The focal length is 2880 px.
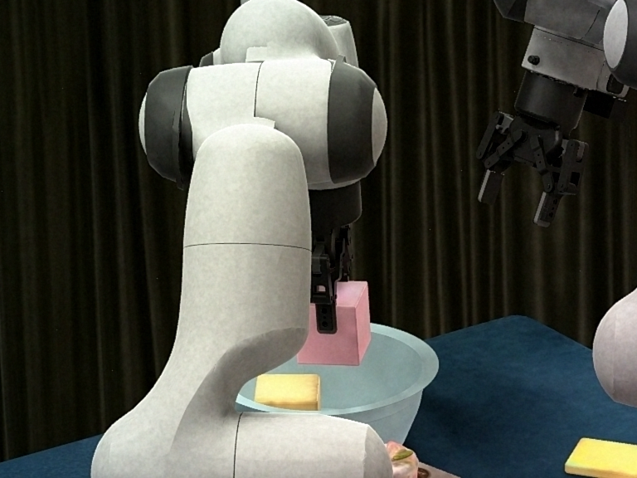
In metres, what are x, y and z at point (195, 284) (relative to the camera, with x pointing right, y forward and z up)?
(-0.104, 2.441, -0.038)

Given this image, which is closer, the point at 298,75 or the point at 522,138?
the point at 298,75

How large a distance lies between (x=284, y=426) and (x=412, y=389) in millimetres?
759

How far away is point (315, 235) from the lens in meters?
3.071

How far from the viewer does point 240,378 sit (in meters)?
2.446

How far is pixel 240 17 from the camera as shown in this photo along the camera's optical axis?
8.580ft

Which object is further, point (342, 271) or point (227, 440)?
point (342, 271)

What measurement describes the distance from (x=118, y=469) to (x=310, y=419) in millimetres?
167

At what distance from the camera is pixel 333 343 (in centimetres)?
312.0

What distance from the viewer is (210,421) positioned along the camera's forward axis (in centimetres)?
241.9

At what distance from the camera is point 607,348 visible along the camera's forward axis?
2.637 m

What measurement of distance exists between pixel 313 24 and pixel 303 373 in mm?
805

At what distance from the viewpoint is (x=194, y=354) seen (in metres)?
2.427

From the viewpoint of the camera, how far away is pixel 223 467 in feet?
7.896

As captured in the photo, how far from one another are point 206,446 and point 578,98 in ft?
3.217

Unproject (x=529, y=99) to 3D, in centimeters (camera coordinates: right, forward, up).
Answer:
(23.8, 324.9, 15.7)

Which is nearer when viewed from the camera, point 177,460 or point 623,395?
point 177,460
